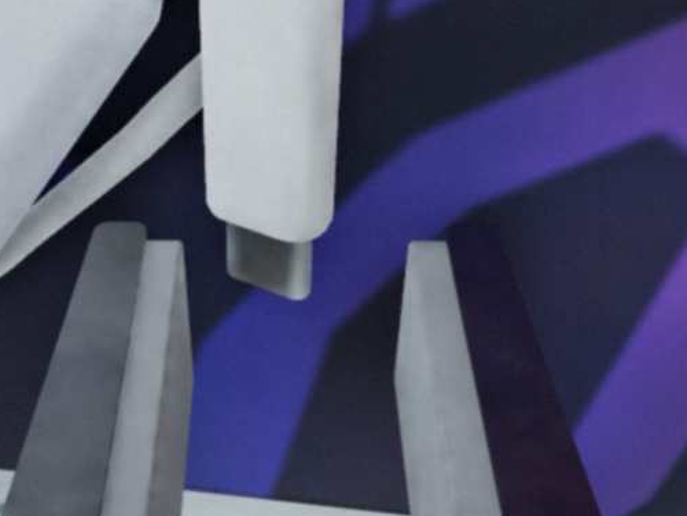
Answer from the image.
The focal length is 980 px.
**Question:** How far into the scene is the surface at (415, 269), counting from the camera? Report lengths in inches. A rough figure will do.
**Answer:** The camera is 3 in from the surface at (415, 269).

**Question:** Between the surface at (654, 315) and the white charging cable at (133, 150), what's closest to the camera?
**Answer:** Going with the white charging cable at (133, 150).

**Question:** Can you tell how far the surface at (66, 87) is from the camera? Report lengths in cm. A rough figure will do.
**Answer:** About 8 cm.

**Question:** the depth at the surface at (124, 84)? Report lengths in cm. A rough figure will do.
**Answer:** Roughly 11 cm from the viewpoint.

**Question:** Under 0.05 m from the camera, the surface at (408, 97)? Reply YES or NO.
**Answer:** NO

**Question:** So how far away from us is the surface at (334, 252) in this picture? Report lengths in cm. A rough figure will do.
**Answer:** Roughly 12 cm from the viewpoint.

